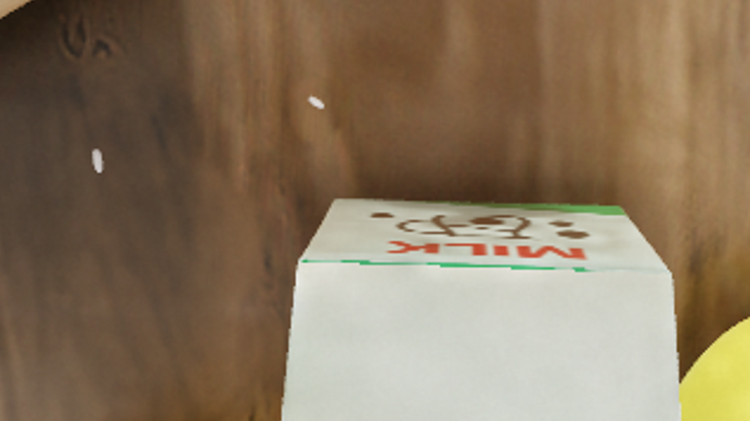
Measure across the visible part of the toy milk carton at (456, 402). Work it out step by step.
True span: about 5.1 cm
Opposite edges: (284, 397), (680, 409)
Span in the image = sqrt((680 - 284)^2 + (409 - 397)^2) = 396 px
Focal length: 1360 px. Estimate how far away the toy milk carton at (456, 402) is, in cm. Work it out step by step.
Distance = focal length * true span / span in the image = 1360 * 5.1 / 396 = 17.5 cm
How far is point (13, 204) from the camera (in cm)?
23.7
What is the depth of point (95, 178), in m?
0.236
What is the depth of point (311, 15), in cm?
22.9
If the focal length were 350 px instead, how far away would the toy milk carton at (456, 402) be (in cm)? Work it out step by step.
Distance = focal length * true span / span in the image = 350 * 5.1 / 396 = 4.5 cm
